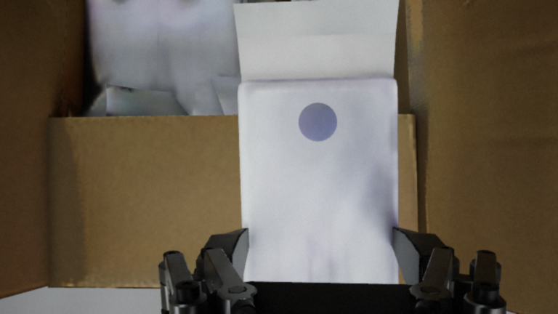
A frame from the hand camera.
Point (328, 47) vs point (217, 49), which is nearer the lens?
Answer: point (328, 47)
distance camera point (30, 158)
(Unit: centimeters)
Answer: around 37.9 centimetres
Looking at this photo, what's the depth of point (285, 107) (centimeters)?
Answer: around 22.4 centimetres
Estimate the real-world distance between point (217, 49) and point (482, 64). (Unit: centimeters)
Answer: around 23.7 centimetres
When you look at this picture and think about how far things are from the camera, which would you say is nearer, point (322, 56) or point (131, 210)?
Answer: point (322, 56)
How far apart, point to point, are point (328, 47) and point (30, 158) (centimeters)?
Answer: around 27.9 centimetres
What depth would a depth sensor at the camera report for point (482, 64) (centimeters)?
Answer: around 34.6 centimetres
